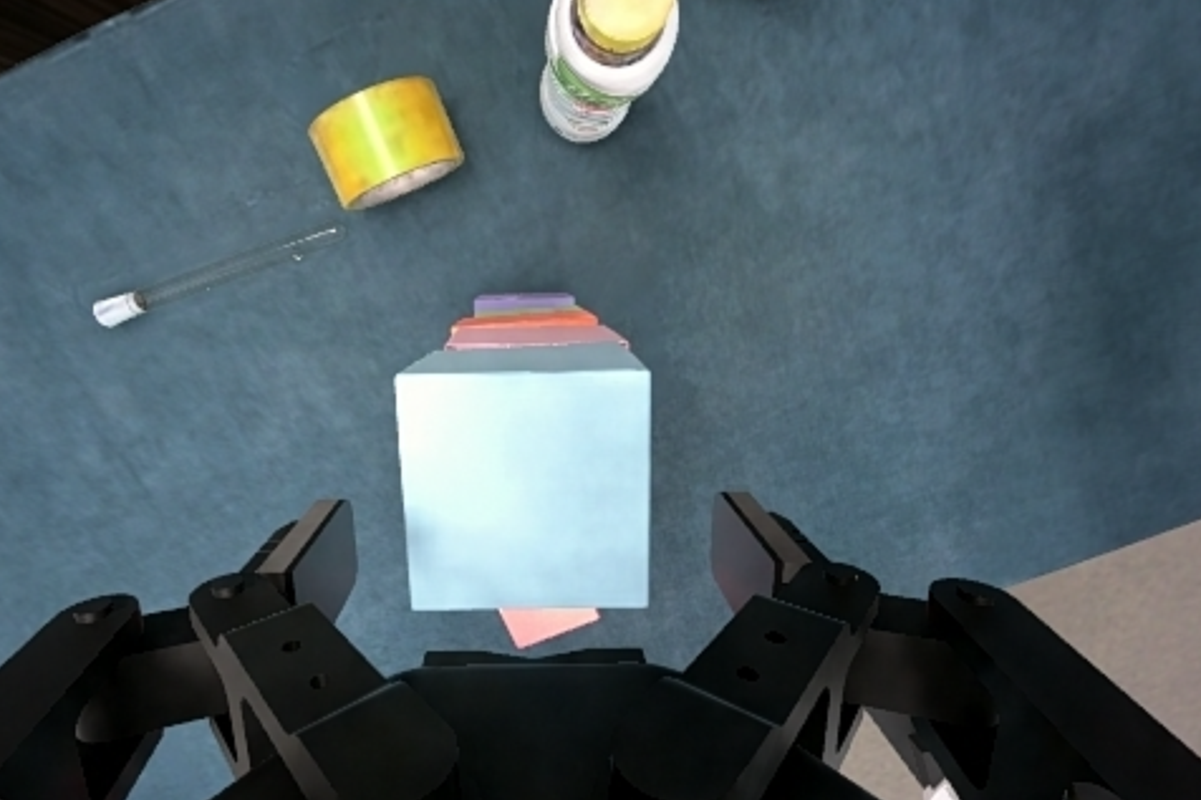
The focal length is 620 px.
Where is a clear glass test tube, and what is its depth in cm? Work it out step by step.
Location: (334, 230)
Edges: (128, 305), (348, 227)
Size in pixels = sqrt((348 - 128)**2 + (305 - 227)**2) = 233 px
True size ~ 18.1 cm
Depth = focal length * true size / size in pixels = 620 * 18.1 / 233 = 48.2 cm
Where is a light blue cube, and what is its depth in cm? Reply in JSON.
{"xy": [526, 498], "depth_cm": 17.1}
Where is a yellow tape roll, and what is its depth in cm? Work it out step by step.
Location: (364, 127)
Edges: (325, 168), (446, 114)
Size in pixels = sqrt((446 - 325)**2 + (168 - 114)**2) = 133 px
True size ~ 8.6 cm
Depth = focal length * true size / size in pixels = 620 * 8.6 / 133 = 40.1 cm
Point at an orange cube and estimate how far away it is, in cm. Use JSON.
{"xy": [591, 321], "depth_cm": 29.8}
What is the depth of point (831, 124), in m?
0.465
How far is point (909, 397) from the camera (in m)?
0.518
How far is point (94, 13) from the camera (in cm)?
77.9
